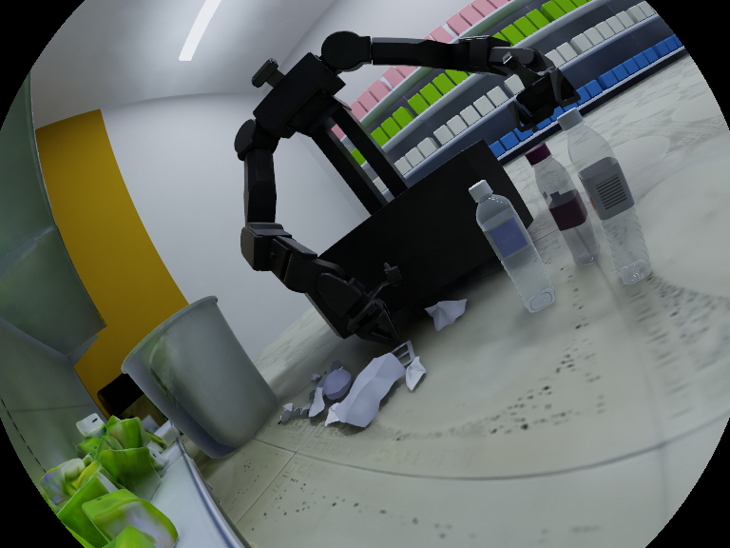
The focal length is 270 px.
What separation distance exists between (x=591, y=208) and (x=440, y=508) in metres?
0.60

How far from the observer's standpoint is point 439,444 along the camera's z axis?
0.813 ft

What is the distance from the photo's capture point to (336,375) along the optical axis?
1.679 ft

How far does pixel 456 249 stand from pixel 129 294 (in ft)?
6.58

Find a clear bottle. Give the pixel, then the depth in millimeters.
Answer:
(551, 190), 297 millimeters

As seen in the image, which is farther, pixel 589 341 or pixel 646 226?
pixel 646 226

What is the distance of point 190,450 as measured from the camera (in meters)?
0.72

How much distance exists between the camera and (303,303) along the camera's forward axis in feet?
7.90

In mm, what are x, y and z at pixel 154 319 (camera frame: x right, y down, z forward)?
(-1447, 310, 1447)

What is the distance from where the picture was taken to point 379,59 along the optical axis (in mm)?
574

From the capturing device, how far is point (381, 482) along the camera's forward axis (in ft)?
0.79

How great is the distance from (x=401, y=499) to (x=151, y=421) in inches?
57.22

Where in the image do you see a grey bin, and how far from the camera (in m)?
(197,392), 0.506 m

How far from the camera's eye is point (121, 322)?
4.123ft

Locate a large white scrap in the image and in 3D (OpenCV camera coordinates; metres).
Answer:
(380, 383), at (0.025, 0.173, 0.401)

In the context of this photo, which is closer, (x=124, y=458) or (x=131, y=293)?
(x=124, y=458)

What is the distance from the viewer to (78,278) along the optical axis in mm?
479

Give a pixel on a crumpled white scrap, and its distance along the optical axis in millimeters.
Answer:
(449, 315), 495 millimeters

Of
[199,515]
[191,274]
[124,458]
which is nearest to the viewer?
[199,515]

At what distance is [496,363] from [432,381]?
10.1 centimetres

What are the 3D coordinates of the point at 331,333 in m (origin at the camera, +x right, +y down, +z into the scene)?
(-0.132, 0.233, 1.036)

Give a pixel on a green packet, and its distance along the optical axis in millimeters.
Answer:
[138,464], 231 millimeters
